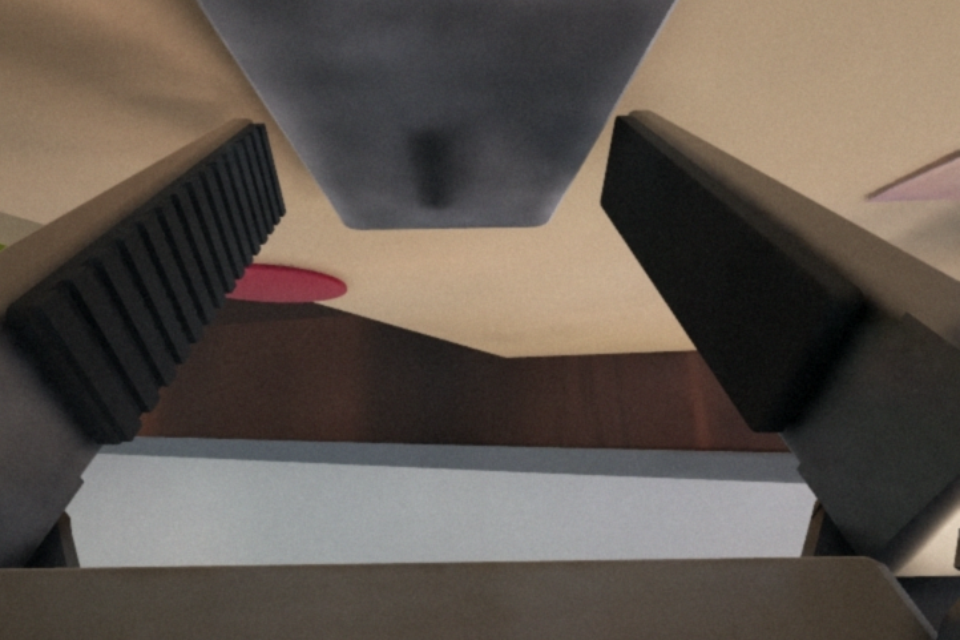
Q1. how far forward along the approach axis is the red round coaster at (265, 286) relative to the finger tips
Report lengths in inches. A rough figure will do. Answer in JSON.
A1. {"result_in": 4}

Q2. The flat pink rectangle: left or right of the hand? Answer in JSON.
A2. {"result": "right"}

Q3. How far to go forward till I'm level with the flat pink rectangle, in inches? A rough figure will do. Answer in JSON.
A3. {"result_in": 1}

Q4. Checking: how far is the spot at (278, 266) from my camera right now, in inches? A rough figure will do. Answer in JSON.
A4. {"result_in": 9}

